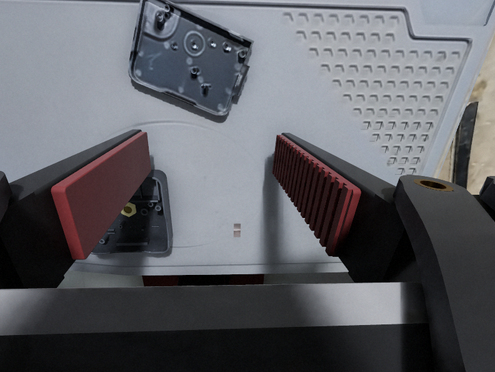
[request] Would you say the black plastic back cover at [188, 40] is less than 4 cm from the gripper's fingertips? (Y/N)
[reply] N
[request] How far would my fingertips travel in a straight line to get to the point at [260, 58]? In centimetres, please. Number only.
[reply] 5.7
